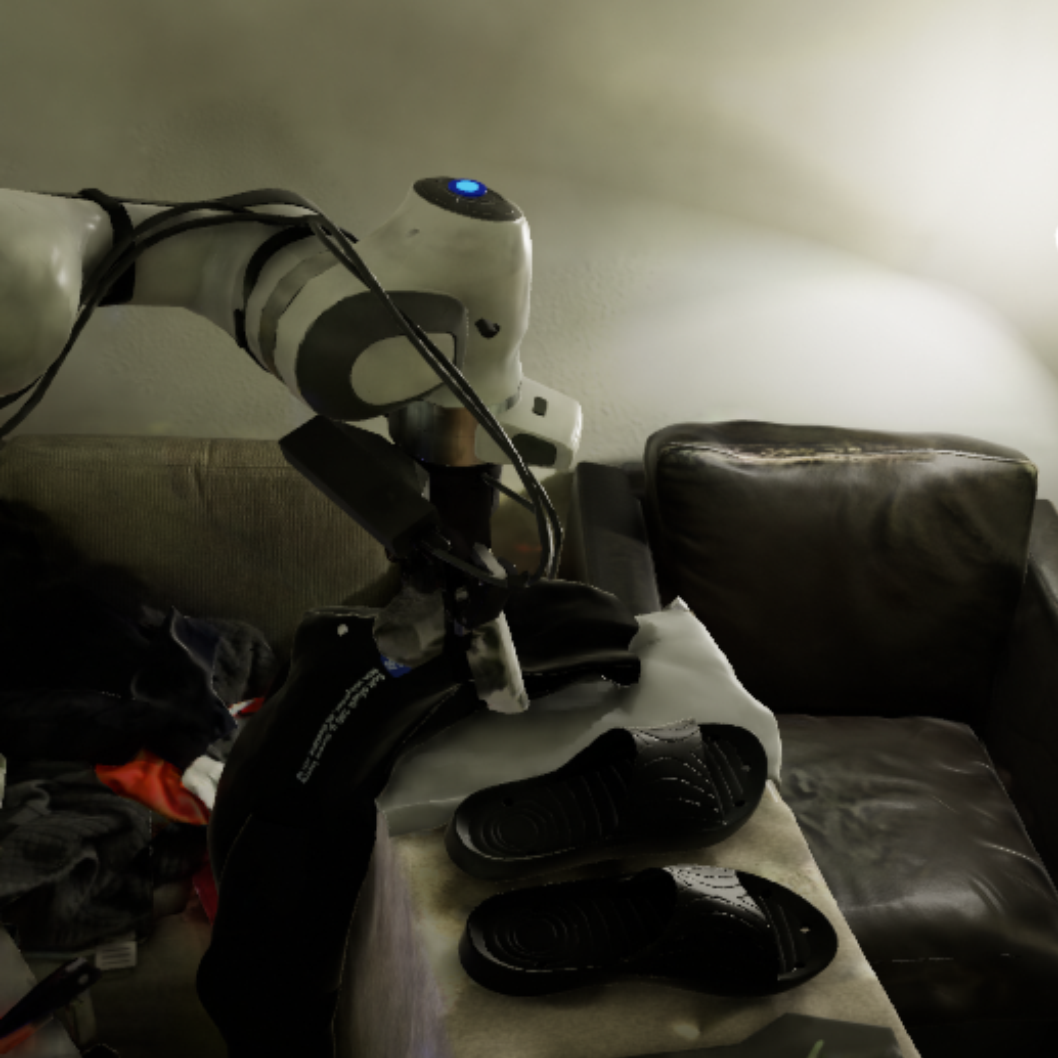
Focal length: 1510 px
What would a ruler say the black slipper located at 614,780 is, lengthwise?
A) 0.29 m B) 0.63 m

A

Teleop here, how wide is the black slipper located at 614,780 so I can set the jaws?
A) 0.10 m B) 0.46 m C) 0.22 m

A

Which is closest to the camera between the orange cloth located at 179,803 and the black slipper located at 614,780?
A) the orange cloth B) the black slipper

B

